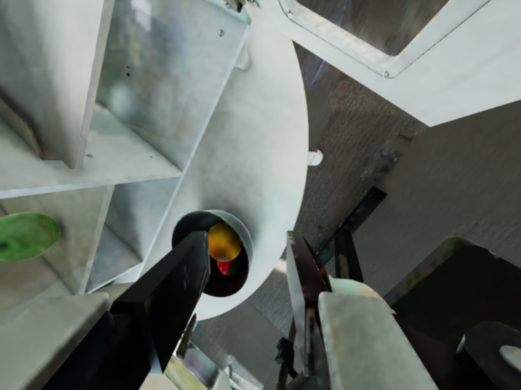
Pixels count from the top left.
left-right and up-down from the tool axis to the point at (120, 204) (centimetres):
left: 30.9, down: 7.2
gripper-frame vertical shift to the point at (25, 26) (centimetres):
up: 15.5
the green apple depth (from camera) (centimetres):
22.0
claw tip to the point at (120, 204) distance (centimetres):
43.8
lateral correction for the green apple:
left
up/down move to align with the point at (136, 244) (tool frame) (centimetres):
down: 16.1
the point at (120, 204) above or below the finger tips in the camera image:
above
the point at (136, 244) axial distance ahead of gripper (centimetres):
28.8
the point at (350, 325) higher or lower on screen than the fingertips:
lower
